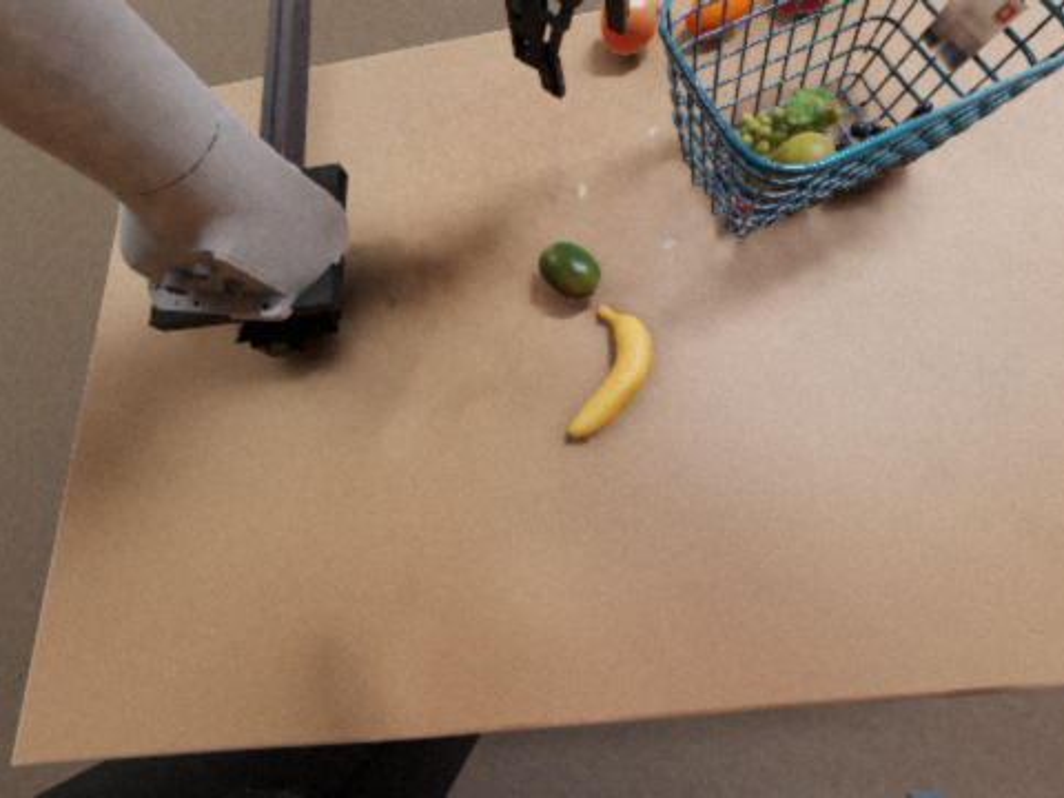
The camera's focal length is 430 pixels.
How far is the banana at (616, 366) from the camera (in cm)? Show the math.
Real size ≈ 13.1 cm
Opposite edges: (600, 430), (629, 317)
Size in pixels = √((629 − 600)² + (430 − 317)²) = 117 px
Depth = focal length × real size ÷ size in pixels = 430 × 13.1 ÷ 117 = 48.1 cm
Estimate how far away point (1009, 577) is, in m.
0.412
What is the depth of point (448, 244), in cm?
56.2
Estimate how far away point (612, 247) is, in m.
0.537
